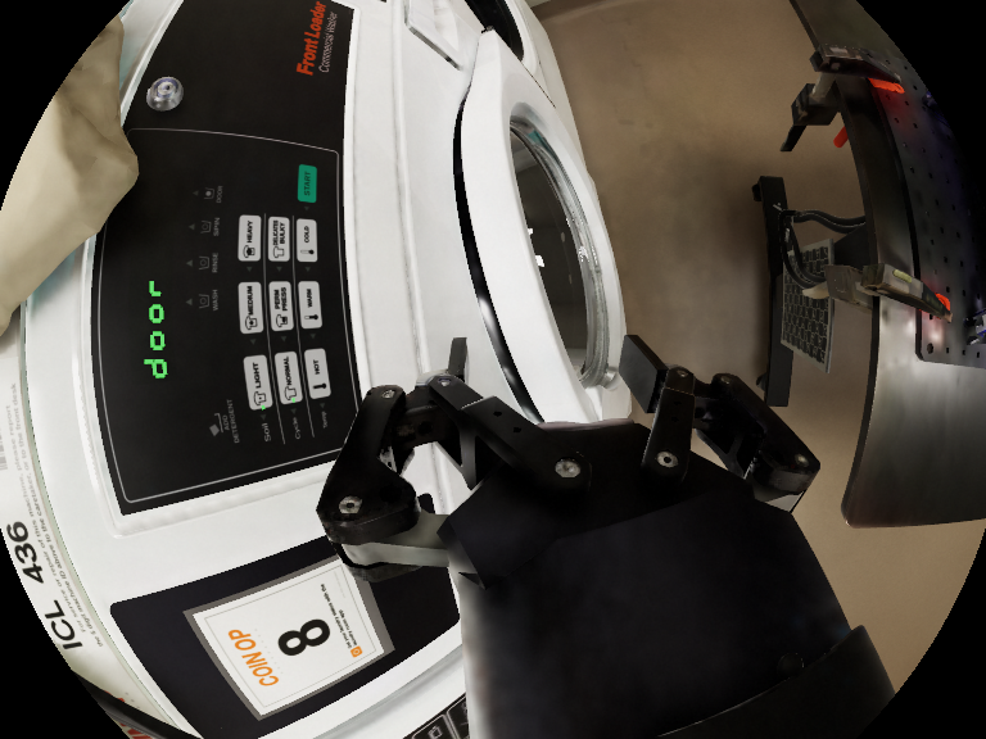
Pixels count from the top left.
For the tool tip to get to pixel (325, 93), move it 0.13 m to the left, 0.15 m up and 0.07 m forward.
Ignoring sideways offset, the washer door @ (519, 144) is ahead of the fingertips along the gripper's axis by 0.42 m.
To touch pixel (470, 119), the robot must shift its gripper 0.04 m to the left, 0.14 m up and 0.19 m forward.
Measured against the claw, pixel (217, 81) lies left.
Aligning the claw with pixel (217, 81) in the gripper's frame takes 0.17 m to the left and 0.16 m up.
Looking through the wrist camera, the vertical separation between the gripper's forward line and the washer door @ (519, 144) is 0.15 m up.
